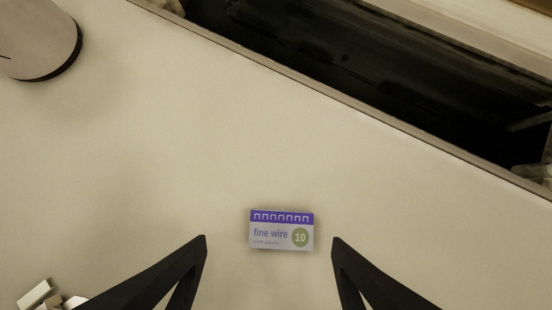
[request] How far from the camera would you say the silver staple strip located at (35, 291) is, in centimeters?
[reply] 14.6
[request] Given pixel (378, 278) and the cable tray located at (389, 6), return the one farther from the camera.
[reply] cable tray located at (389, 6)
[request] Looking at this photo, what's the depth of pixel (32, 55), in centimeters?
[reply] 15.8
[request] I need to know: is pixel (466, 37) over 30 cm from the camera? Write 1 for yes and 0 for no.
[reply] 0
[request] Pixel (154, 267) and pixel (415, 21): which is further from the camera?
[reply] pixel (415, 21)
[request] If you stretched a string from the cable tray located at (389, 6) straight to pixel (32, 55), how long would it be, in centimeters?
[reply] 29.5
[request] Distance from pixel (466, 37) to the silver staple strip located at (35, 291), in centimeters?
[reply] 37.7
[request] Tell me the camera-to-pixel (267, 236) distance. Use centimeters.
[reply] 14.3
